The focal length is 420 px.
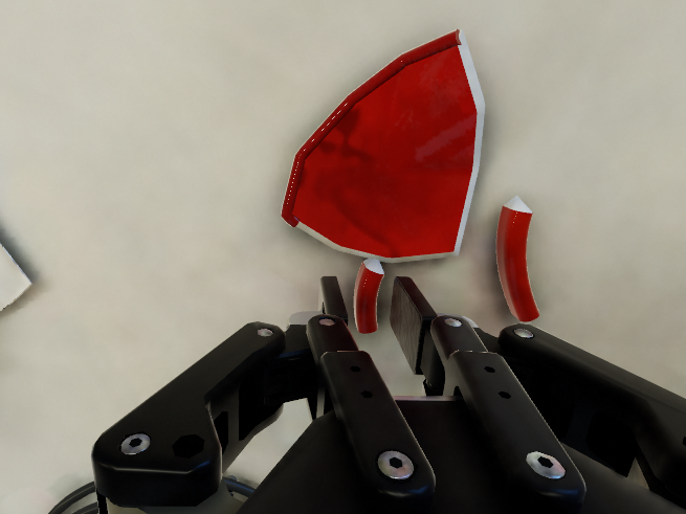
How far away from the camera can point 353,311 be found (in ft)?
0.646

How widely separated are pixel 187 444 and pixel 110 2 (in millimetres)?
158

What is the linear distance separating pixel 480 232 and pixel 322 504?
14.7cm

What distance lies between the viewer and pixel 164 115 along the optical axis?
0.526 feet

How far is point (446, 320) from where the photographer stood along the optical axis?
13.0 cm

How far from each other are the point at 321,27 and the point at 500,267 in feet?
0.405

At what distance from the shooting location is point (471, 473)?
79mm

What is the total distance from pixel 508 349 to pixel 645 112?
0.416 ft

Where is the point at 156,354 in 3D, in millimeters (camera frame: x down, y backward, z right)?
(47, -193, -91)

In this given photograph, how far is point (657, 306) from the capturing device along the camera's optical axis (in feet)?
0.700

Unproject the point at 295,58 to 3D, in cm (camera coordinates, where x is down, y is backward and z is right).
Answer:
(-7.7, -16.0, -1.9)

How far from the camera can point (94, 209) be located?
0.168m

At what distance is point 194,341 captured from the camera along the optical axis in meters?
0.193

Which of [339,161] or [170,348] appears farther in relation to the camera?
[170,348]

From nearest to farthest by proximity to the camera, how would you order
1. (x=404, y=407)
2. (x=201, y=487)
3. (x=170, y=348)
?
(x=201, y=487)
(x=404, y=407)
(x=170, y=348)

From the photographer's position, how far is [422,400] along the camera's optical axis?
0.099 meters

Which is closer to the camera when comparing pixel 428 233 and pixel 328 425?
pixel 328 425

